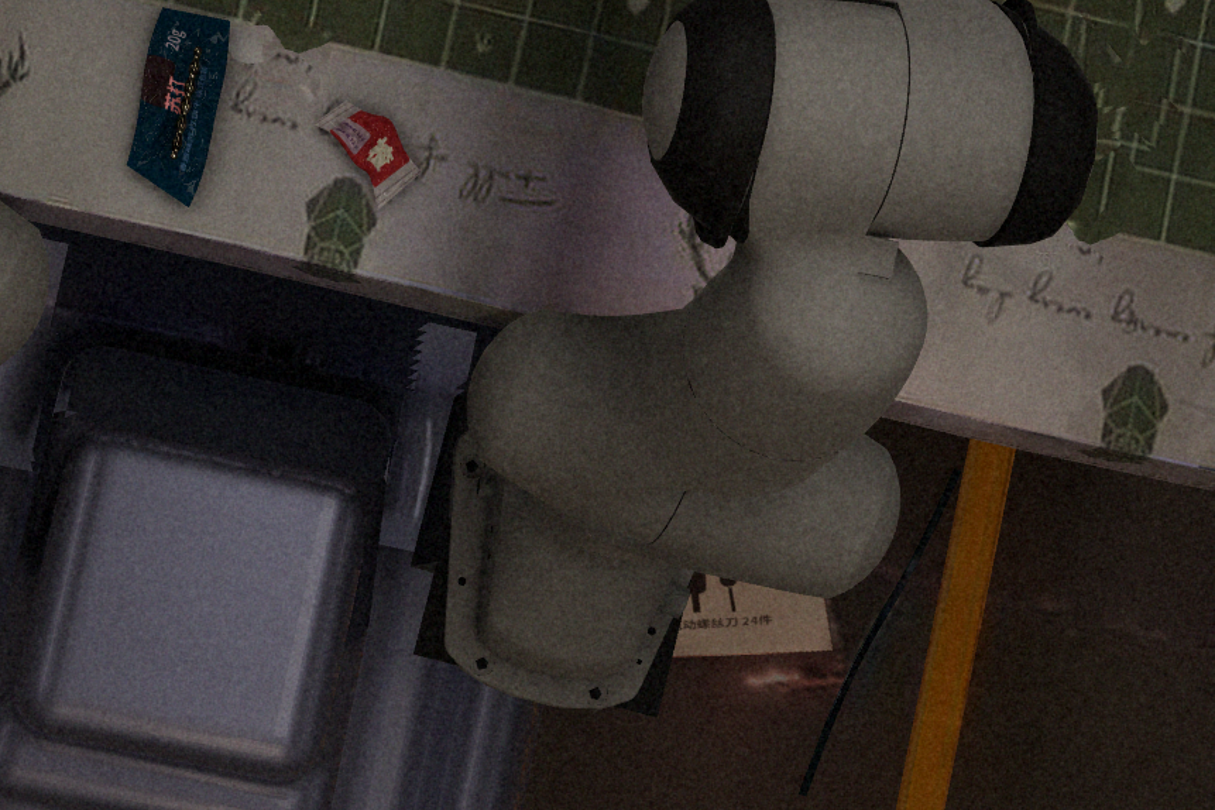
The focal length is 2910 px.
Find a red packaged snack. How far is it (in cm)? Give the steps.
Pixel: (359, 140)
Opposite edges: (340, 105), (401, 188)
Size in the image = √((401 − 340)² + (188 − 105)²) = 103 px
True size ≈ 7.1 cm
Depth = focal length × true size ÷ size in the image = 2910 × 7.1 ÷ 103 = 200.6 cm
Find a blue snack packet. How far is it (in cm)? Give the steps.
Pixel: (150, 151)
Opposite edges: (161, 189), (196, 14)
Size in the image = √((196 − 161)² + (189 − 14)²) = 178 px
True size ≈ 12.3 cm
Depth = focal length × true size ÷ size in the image = 2910 × 12.3 ÷ 178 = 201.1 cm
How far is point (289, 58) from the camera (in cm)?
201.2
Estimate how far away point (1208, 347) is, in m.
2.076
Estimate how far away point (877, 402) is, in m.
1.413
